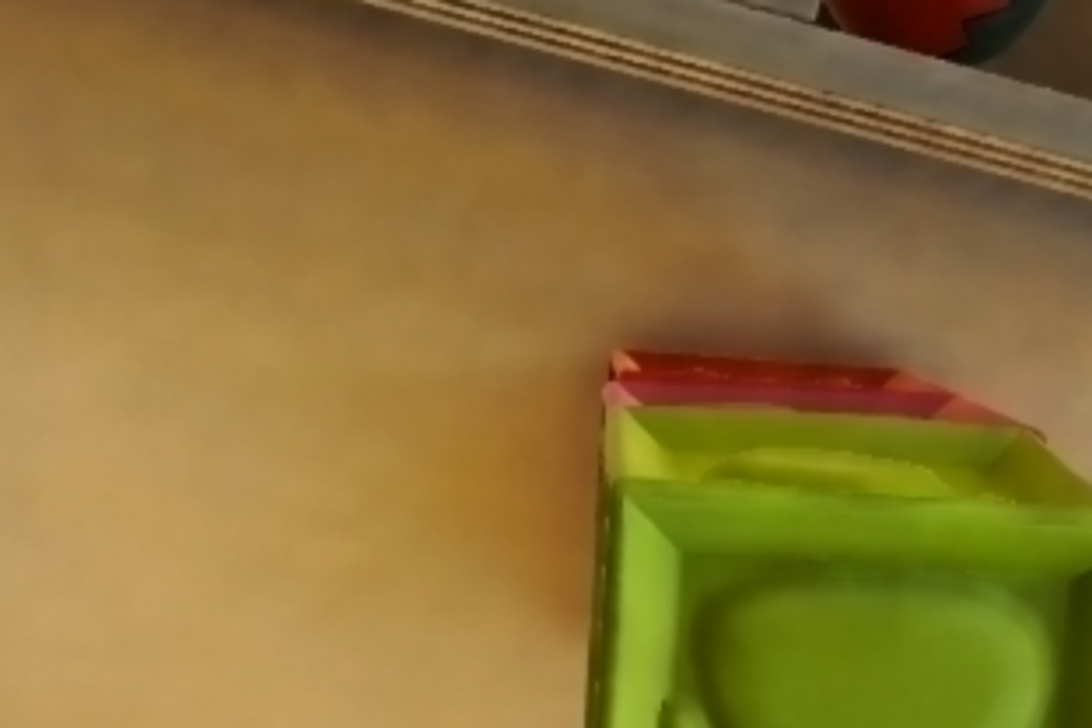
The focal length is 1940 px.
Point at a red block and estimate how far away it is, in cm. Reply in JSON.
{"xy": [827, 379], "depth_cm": 33.0}
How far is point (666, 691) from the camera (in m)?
0.193
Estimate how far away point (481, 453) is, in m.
0.351
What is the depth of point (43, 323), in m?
0.348
